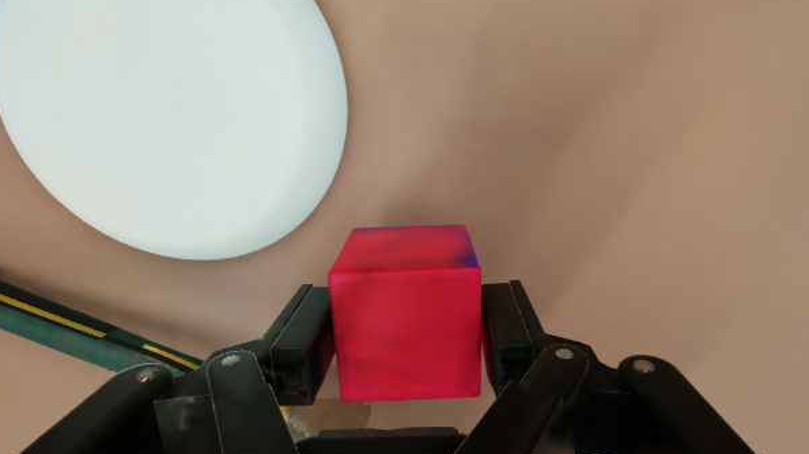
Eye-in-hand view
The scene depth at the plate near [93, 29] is 209 millimetres.
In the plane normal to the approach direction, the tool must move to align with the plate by 151 millimetres left and 108 millimetres up.
